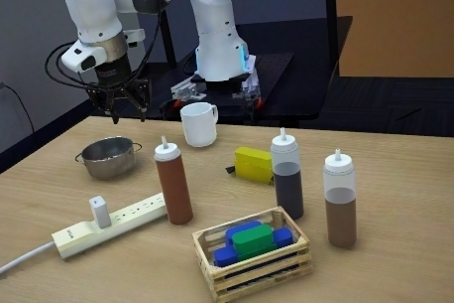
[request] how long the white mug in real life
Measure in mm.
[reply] 115
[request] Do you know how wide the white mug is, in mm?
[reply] 79
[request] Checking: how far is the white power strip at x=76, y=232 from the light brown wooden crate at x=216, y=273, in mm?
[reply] 319
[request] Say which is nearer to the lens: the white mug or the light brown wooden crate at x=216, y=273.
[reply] light brown wooden crate
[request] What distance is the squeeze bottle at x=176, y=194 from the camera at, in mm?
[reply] 911
